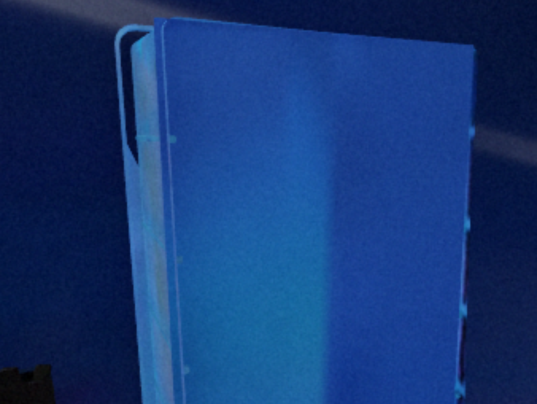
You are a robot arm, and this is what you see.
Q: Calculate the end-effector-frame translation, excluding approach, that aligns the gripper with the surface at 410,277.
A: Right 0.027 meters, then up 0.003 meters
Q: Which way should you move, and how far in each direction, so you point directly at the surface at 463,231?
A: Right 0.043 meters, then up 0.015 meters
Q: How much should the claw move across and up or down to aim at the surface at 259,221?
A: Left 0.014 meters, then up 0.023 meters
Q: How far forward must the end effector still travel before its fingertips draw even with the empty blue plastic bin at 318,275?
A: Approx. 0.041 meters
